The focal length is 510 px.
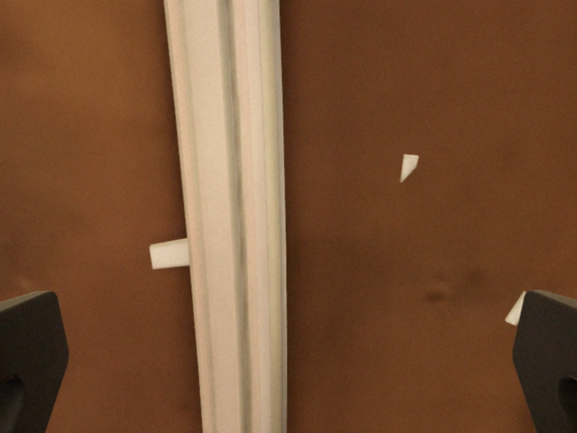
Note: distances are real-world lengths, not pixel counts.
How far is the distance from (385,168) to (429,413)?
8.1 centimetres

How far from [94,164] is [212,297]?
45 millimetres

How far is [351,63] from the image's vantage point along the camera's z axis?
4.86 inches

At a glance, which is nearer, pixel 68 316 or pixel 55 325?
pixel 55 325

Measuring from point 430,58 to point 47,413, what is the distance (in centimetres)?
10.9

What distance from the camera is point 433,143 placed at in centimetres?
13.1

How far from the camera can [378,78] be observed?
125 millimetres

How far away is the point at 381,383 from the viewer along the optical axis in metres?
0.156

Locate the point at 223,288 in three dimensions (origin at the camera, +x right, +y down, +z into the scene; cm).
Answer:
(-1.6, 1.8, 12.7)

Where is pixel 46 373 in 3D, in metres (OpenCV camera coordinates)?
(-0.038, 0.025, 0.082)

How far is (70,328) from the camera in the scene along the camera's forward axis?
0.477 feet

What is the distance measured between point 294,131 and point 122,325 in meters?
0.073

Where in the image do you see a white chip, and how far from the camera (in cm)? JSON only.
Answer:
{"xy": [161, 255], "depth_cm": 13.6}

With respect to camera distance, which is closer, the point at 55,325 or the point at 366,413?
the point at 55,325

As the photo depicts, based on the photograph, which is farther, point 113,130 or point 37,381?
point 113,130

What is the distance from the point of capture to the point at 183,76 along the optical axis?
108 mm

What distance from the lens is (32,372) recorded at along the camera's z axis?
78mm

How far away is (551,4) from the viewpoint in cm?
12.1
